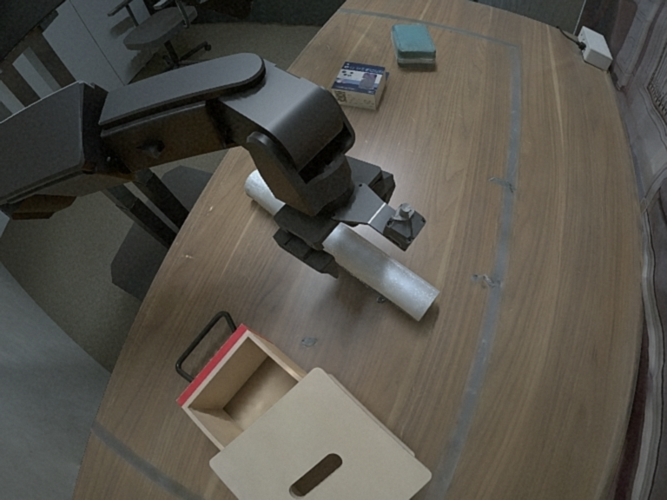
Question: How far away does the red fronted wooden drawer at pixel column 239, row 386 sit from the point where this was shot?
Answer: 379 mm.

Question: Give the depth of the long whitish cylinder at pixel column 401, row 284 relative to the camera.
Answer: 381 mm.

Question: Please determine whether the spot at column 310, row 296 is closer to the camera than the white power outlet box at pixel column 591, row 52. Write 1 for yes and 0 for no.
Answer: 1

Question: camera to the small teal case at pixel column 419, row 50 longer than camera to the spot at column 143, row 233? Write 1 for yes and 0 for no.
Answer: 0

